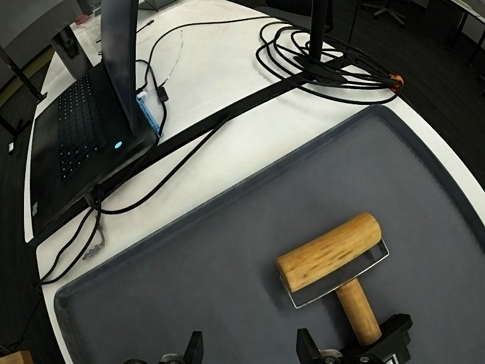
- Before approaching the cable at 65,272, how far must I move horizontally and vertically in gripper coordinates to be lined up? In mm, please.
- 275 millimetres left / 14 millimetres down.
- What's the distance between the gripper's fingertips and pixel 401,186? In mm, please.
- 286 millimetres.
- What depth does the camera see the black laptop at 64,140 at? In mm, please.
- 333 millimetres.
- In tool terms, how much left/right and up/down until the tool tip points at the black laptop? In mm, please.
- 352 millimetres left / 211 millimetres up.
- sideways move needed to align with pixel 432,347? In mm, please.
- 246 millimetres right.
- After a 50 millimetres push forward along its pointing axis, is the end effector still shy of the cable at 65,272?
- Yes.
